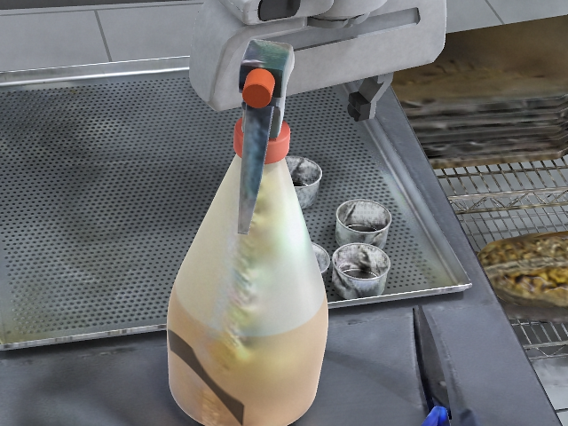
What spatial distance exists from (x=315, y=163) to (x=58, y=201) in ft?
0.670

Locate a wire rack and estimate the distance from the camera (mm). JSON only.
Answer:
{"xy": [543, 267], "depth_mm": 2259}

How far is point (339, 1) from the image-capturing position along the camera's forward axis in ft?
3.187

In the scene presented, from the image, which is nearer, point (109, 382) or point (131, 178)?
point (109, 382)

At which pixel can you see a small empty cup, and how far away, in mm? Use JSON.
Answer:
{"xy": [361, 265], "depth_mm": 1060}

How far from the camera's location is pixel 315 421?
36.93 inches

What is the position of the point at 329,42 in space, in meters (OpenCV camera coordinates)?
(0.033, -0.123, 1.023)

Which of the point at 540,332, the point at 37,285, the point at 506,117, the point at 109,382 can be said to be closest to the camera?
the point at 109,382

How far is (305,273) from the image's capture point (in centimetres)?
87.4

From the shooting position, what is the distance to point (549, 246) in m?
2.308

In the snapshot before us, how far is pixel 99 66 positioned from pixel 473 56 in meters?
0.957

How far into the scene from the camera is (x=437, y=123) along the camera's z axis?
1.981 meters

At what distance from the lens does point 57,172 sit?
1133 mm

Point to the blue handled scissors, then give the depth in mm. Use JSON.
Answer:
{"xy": [438, 408], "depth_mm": 942}

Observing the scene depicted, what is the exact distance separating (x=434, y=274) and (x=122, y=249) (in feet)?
0.769

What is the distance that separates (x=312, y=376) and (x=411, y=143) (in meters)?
0.348

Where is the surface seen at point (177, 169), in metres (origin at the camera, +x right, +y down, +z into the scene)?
(-0.086, -0.036, 1.149)

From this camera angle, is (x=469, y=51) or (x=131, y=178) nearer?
(x=131, y=178)

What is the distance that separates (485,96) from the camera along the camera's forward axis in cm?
200.5

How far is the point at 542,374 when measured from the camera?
232.8 cm
